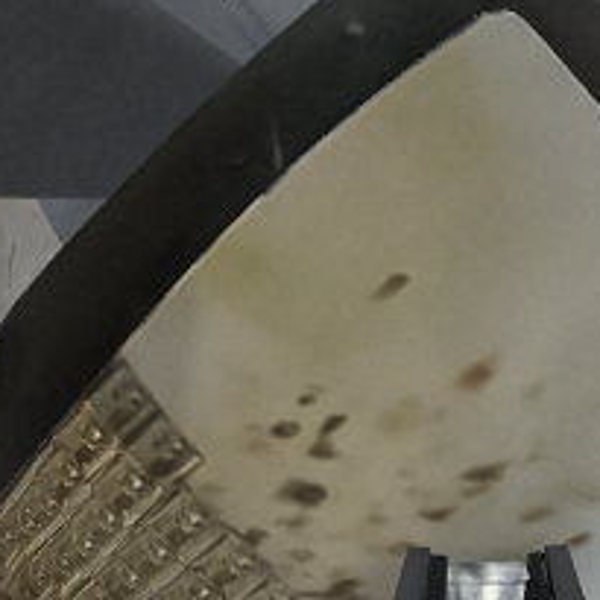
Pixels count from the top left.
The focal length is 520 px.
Which is closer to where the photo was taken from, the surface at column 557, row 501 or the surface at column 232, row 583?
Answer:
The surface at column 557, row 501.
Please tell me whether the surface at column 308, row 338 or the surface at column 253, row 1 is farther from the camera.
Answer:
The surface at column 253, row 1.
How far is the surface at column 408, row 180 from the surface at column 308, row 338 in cm?
Answer:
~3.3 centimeters.
If I'm looking through this camera, how far away is the surface at column 320, row 460 in cm?
Answer:
~9.9 centimeters.
How much distance lies between the surface at column 557, row 501 and the surface at column 320, row 460, point to point in cm?
Answer:
~4.6 centimeters.
